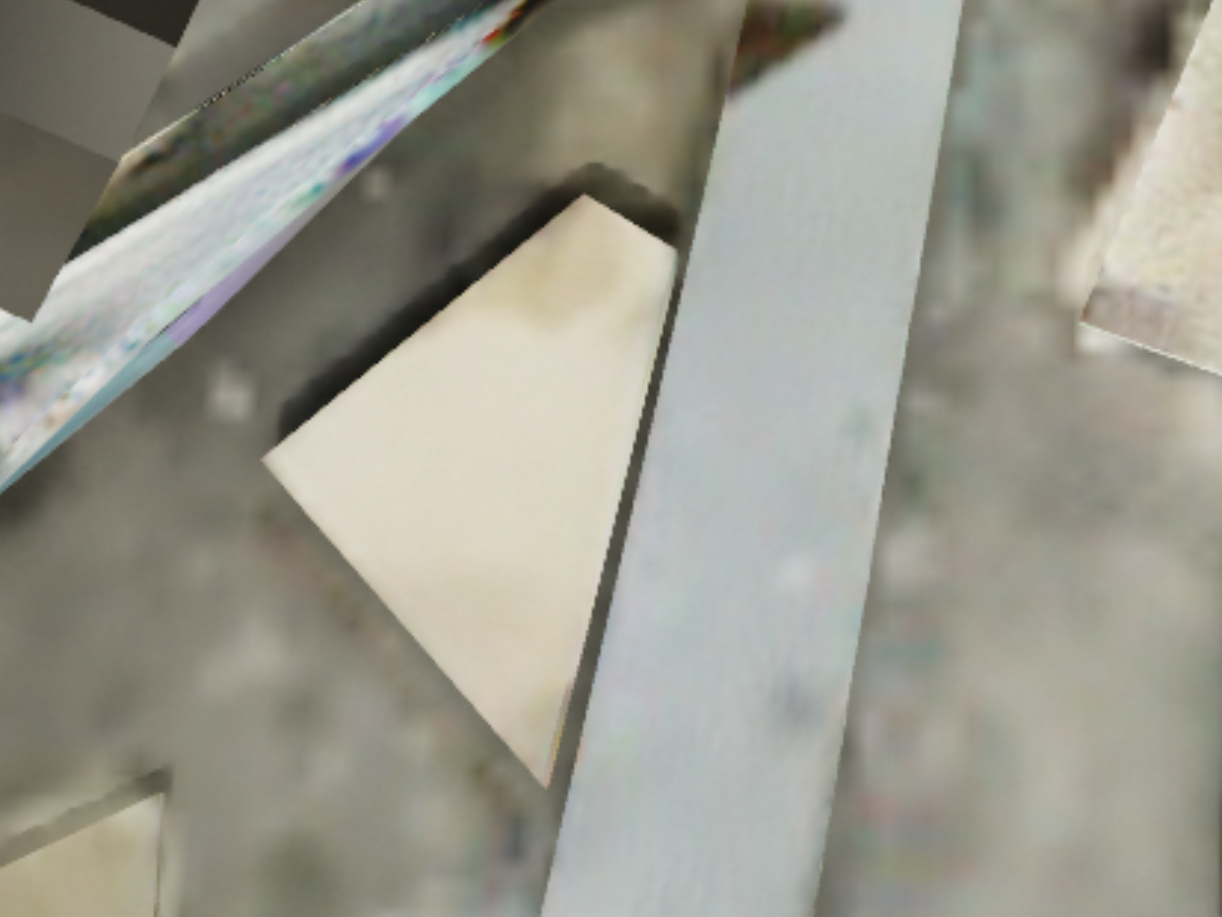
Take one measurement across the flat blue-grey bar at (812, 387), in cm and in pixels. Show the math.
Physical span ≈ 2.1 cm
Endpoints: (669, 355), (896, 406)
Span in pixels = √((896 − 669)² + (406 − 355)²) = 233 px
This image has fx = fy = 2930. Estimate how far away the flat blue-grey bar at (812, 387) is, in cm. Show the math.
Distance from the camera = focal length × physical span / span in pixels = 2930 × 2.1 / 233 = 26.4 cm
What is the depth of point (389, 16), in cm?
27.8
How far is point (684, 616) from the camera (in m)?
0.26
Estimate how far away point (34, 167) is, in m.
0.17
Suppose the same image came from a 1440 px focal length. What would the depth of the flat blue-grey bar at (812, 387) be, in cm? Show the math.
Distance from the camera = focal length × physical span / span in pixels = 1440 × 2.1 / 233 = 13.0 cm
